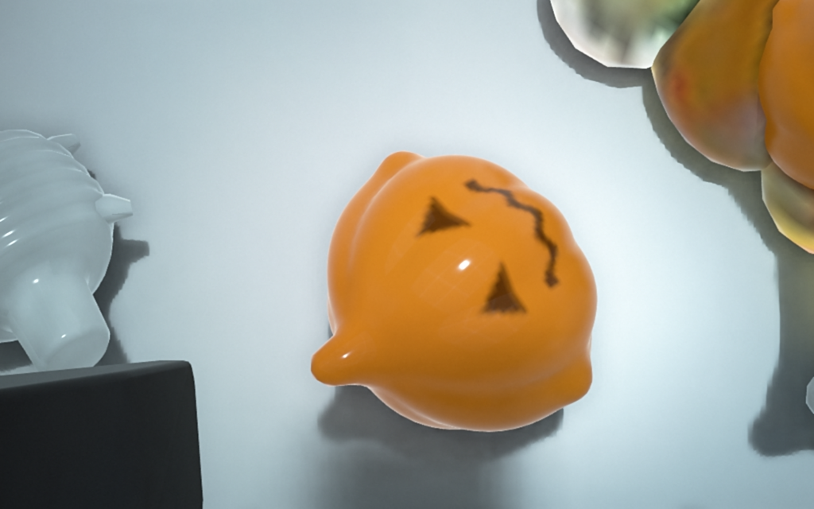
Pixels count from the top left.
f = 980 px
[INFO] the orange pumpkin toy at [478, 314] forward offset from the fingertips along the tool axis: 1.5 in
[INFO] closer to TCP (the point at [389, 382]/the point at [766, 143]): the point at [389, 382]
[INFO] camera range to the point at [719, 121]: 5.4 in
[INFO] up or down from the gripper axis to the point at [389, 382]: down
